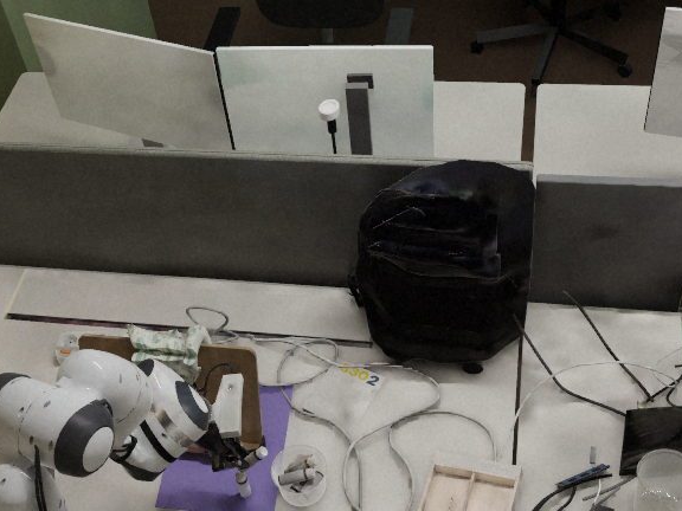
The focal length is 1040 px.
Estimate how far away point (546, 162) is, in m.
2.775
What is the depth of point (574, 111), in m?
2.894
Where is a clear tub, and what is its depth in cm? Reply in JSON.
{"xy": [283, 464], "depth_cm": 221.8}
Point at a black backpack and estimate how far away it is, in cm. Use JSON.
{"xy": [412, 243], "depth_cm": 214.7}
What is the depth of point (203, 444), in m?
2.011
